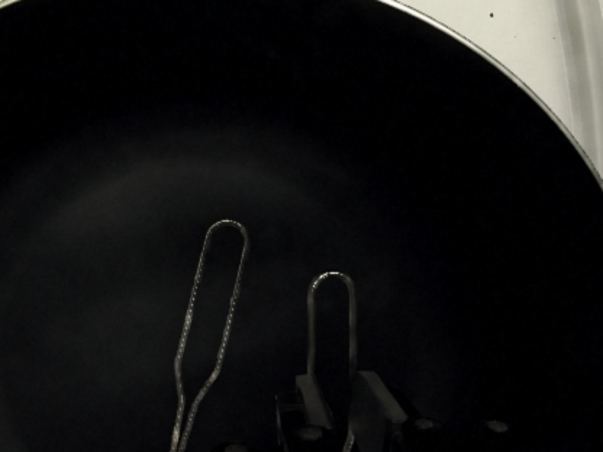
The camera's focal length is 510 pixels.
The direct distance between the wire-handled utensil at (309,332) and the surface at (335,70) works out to 7.7 centimeters.
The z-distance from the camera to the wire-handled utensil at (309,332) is 15.4 centimeters.
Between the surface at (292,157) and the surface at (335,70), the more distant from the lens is the surface at (292,157).
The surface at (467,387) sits 20.2 centimeters from the camera.
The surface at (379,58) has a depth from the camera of 11.8 centimeters.
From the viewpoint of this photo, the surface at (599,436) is 13.1 centimeters away.
